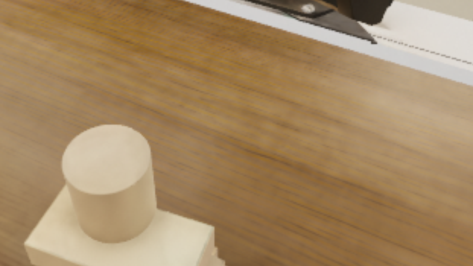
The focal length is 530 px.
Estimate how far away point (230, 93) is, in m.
0.324
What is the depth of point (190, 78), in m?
0.333
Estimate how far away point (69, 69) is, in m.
0.337
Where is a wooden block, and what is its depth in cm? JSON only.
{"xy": [172, 260], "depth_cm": 18.1}
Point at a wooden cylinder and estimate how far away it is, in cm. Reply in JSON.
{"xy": [122, 207], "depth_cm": 17.1}
